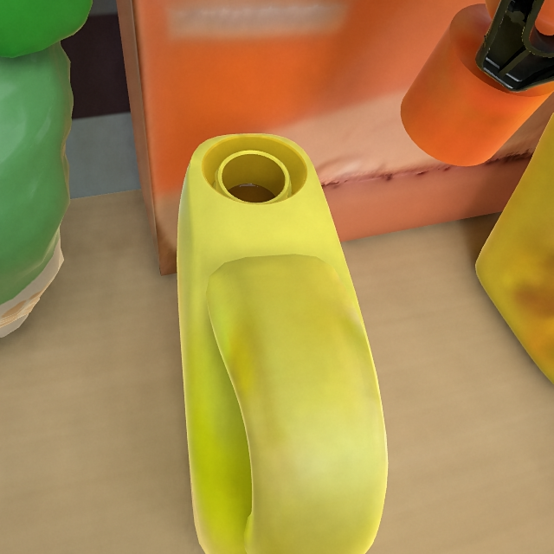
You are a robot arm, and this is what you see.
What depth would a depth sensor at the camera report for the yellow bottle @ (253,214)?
Close to 19.5 cm.
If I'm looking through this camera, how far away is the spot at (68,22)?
Estimated at 21.0 cm.
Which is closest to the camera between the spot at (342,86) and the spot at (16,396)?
The spot at (342,86).
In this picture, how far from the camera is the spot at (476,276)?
Close to 43.7 cm.
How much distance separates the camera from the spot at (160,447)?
Its depth is about 34.5 cm.
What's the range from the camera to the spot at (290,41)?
26.3 cm.
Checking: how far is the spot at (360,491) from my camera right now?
13.0 cm, roughly.
